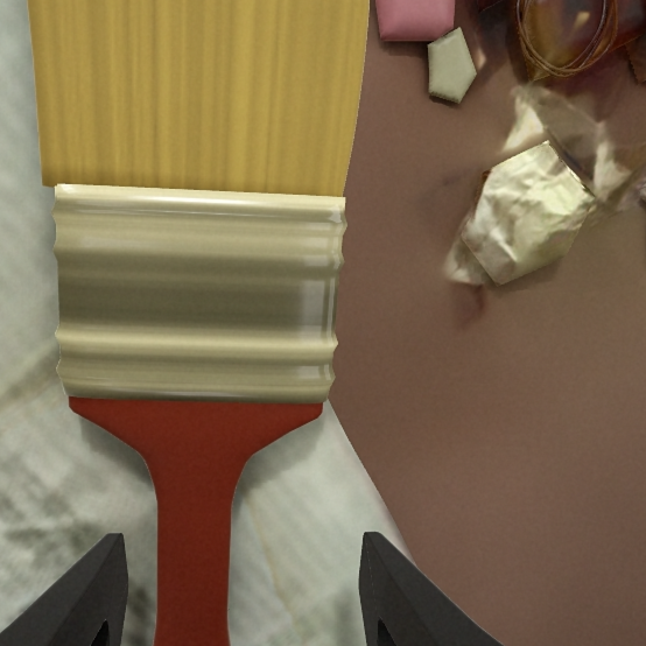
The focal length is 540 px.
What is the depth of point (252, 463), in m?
0.125
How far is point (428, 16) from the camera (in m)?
0.762
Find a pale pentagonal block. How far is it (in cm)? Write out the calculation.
Position in the image: (451, 76)
Opposite edges: (429, 65), (474, 65)
Size in pixels = 474 - 429 = 45 px
True size: about 6.5 cm
Depth = focal length * true size / size in pixels = 540 * 6.5 / 45 = 78.0 cm
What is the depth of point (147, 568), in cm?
12.8
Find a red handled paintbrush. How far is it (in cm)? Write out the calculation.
Position in the image: (204, 123)
Opposite edges: (55, 335), (335, 335)
Size in pixels = 335 - 55 = 280 px
True size: about 5.3 cm
Depth = focal length * true size / size in pixels = 540 * 5.3 / 280 = 10.2 cm
